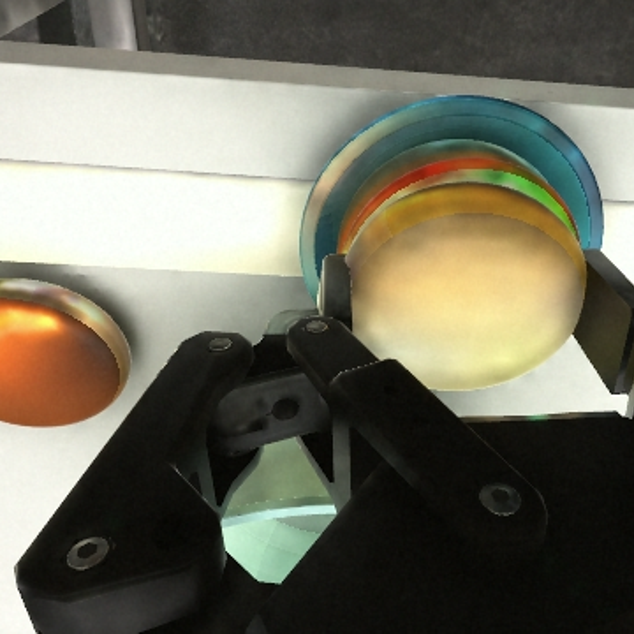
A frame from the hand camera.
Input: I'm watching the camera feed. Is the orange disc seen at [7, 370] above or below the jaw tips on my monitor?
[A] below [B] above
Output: A
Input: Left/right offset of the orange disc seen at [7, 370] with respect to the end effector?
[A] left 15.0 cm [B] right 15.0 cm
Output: A
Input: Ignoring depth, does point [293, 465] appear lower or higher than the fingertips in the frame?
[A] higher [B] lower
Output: B
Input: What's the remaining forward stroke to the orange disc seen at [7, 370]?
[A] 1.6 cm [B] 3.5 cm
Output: B
